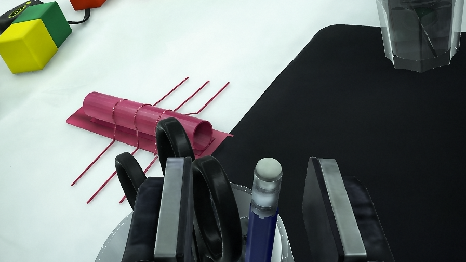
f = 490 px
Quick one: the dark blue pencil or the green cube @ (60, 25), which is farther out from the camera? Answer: green cube
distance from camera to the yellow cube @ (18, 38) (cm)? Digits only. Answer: 61.5
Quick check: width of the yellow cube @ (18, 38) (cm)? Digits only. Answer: 6.8
